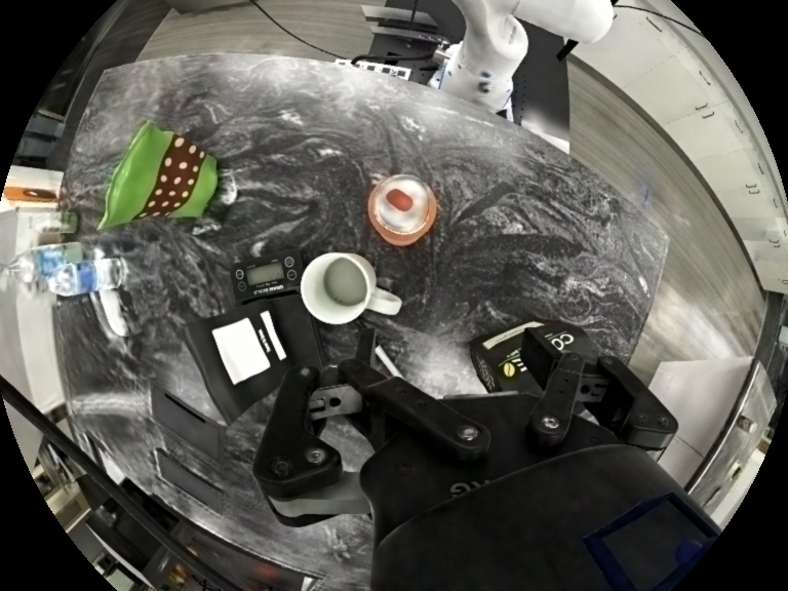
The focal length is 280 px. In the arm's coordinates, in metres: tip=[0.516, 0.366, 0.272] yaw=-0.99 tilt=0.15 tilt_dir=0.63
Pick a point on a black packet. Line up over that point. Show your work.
Black packet: pixel (221, 348)
Spot straight below the gripper: (419, 286)
Error right in the picture ≈ -0.245 m
Error up in the picture ≈ -0.059 m
Picture right, in the arm's axes = (cos(yaw), sin(yaw)) = (cos(-0.99), sin(-0.99)) = (0.549, -0.836)
Picture up, in the arm's axes = (-sin(yaw), cos(yaw)) = (0.836, 0.549)
Move = error right * picture right + error up * picture up = -0.245 * (0.549, -0.836) + (-0.059) * (0.836, 0.549) = (-0.184, 0.172) m
New position = tip + move = (0.516, 0.366) + (-0.184, 0.172) = (0.332, 0.538) m
Length of the move = sqrt((-0.184)^2 + 0.172^2) = 0.252 m
Lined up already (within 0.02 m)? 0.252 >= 0.02, so no
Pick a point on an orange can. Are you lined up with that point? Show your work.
Orange can: pixel (412, 201)
Spot straight below the gripper: (419, 286)
Error right in the picture ≈ -0.019 m
Error up in the picture ≈ 0.095 m
Picture right, in the arm's axes = (cos(yaw), sin(yaw)) = (cos(-0.99), sin(-0.99)) = (0.549, -0.836)
Picture up, in the arm's axes = (-sin(yaw), cos(yaw)) = (0.836, 0.549)
Move = error right * picture right + error up * picture up = -0.019 * (0.549, -0.836) + 0.095 * (0.836, 0.549) = (0.069, 0.068) m
New position = tip + move = (0.516, 0.366) + (0.069, 0.068) = (0.585, 0.434) m
Length of the move = sqrt(0.069^2 + 0.068^2) = 0.097 m
Lined up (within 0.02 m)? 0.097 >= 0.02, so no
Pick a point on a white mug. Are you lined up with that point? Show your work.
White mug: pixel (338, 282)
Spot straight below the gripper: (419, 286)
Error right in the picture ≈ -0.118 m
Error up in the picture ≈ 0.007 m
Picture right, in the arm's axes = (cos(yaw), sin(yaw)) = (cos(-0.99), sin(-0.99)) = (0.549, -0.836)
Picture up, in the arm's axes = (-sin(yaw), cos(yaw)) = (0.836, 0.549)
Move = error right * picture right + error up * picture up = -0.118 * (0.549, -0.836) + 0.007 * (0.836, 0.549) = (-0.059, 0.102) m
New position = tip + move = (0.516, 0.366) + (-0.059, 0.102) = (0.457, 0.468) m
Length of the move = sqrt((-0.059)^2 + 0.102^2) = 0.118 m
Lined up (within 0.02 m)? 0.118 >= 0.02, so no
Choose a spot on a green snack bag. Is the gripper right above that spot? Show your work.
Green snack bag: pixel (169, 159)
Spot straight below the gripper: (419, 286)
Error right in the picture ≈ -0.347 m
Error up in the picture ≈ 0.192 m
Picture right, in the arm's axes = (cos(yaw), sin(yaw)) = (cos(-0.99), sin(-0.99)) = (0.549, -0.836)
Picture up, in the arm's axes = (-sin(yaw), cos(yaw)) = (0.836, 0.549)
Move = error right * picture right + error up * picture up = -0.347 * (0.549, -0.836) + 0.192 * (0.836, 0.549) = (-0.030, 0.395) m
New position = tip + move = (0.516, 0.366) + (-0.030, 0.395) = (0.486, 0.761) m
Length of the move = sqrt((-0.030)^2 + 0.395^2) = 0.396 m
Lined up (within 0.02 m)? 0.396 >= 0.02, so no
